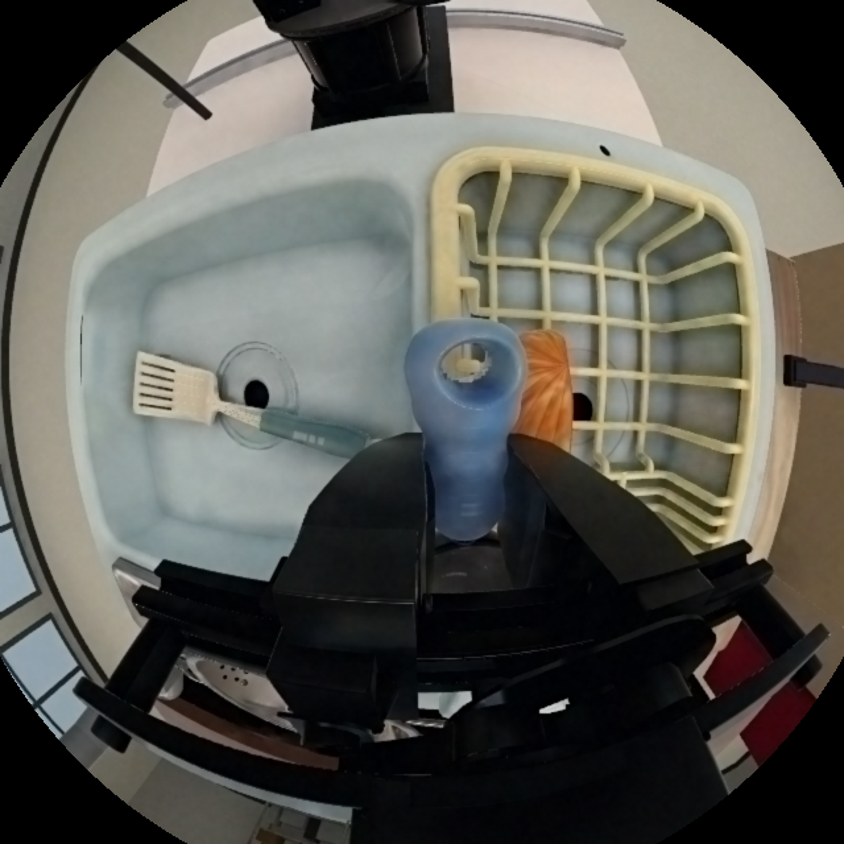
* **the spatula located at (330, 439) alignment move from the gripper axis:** Left by 0.06 m, down by 0.02 m.
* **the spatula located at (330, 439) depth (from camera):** 0.16 m.
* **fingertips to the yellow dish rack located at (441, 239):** 0.07 m.
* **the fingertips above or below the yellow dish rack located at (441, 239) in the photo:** Below.
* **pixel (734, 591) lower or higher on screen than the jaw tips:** Lower.
